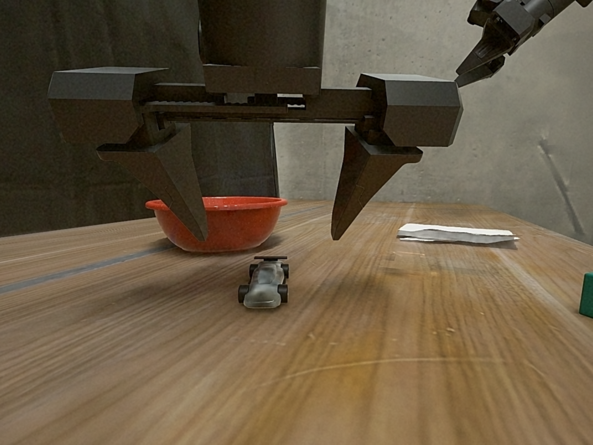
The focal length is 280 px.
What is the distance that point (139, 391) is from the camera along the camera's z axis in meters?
0.103

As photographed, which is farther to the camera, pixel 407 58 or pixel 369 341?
pixel 407 58

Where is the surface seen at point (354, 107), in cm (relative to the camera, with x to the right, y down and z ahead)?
(3.0, -6.1, 14.6)

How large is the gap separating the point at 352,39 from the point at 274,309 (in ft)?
3.971

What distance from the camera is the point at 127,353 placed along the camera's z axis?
0.126m

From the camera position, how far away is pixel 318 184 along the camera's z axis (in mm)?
1201

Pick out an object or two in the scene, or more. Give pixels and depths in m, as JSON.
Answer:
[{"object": "white towel", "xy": [406, 230], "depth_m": 0.388}]

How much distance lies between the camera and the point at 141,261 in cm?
27.3

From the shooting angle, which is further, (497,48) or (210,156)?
(210,156)

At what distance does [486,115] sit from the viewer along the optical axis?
0.928 m

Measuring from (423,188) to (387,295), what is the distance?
0.951 meters

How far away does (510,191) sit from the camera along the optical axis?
924 mm

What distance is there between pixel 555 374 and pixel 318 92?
15.2 cm

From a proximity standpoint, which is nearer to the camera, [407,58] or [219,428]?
[219,428]

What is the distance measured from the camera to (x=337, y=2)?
1.085m

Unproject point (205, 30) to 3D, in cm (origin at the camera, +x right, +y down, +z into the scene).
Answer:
(-3.9, -8.1, 11.7)

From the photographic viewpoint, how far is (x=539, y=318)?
0.520 feet

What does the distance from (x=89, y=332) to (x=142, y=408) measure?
73 millimetres
